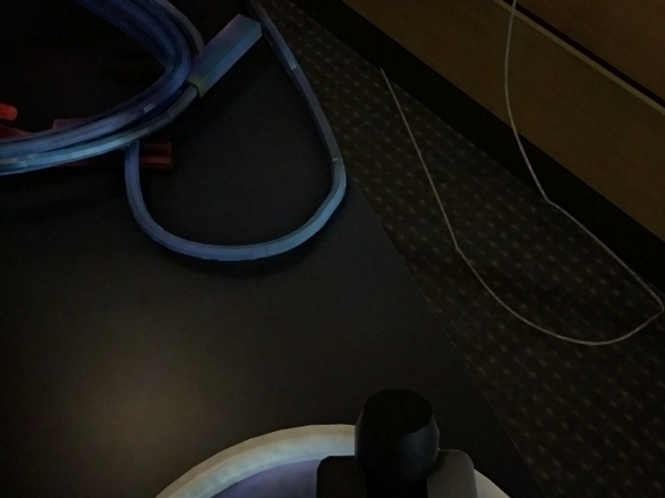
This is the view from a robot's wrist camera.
The gap between the jaw tips and the cable hank at [148, 224] is about 20 centimetres.
